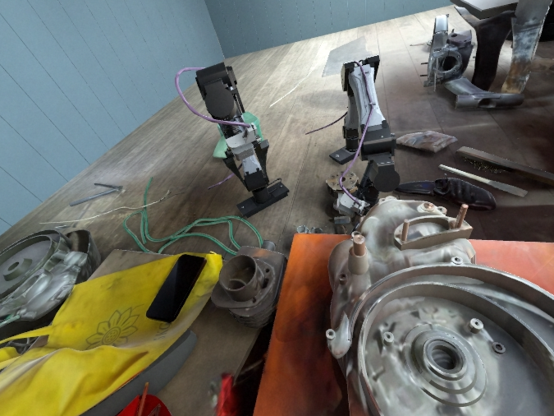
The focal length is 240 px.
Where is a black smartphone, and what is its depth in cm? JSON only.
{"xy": [167, 293], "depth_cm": 59.1}
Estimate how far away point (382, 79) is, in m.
1.589
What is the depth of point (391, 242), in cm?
36.8
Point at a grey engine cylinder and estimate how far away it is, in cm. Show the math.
Pixel: (237, 293)
Opposite edges: (238, 322), (257, 247)
Size in pixels = sqrt((257 - 238)^2 + (322 - 247)^2) = 77 px
True size ≈ 15.1 cm
Distance = focal length * true size / size in pixels = 240 * 15.1 / 77 = 47.1 cm
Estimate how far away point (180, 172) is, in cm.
135.7
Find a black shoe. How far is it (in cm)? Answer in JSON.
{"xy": [454, 195], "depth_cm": 74.1}
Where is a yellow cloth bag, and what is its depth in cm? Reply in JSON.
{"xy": [81, 344], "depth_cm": 54.9}
